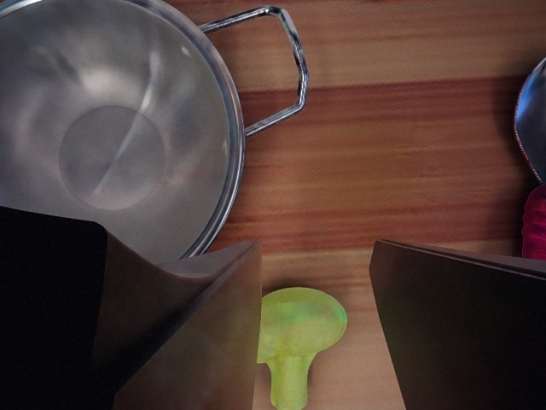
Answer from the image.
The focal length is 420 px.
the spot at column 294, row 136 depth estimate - 5.9 inches.
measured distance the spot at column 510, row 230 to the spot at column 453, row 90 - 2.1 inches.
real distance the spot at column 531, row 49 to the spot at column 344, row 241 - 3.8 inches.
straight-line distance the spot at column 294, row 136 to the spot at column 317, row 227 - 1.3 inches.
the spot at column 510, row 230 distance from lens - 5.9 inches.
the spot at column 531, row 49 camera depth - 6.0 inches.
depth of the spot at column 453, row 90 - 6.0 inches.
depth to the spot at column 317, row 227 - 5.9 inches.
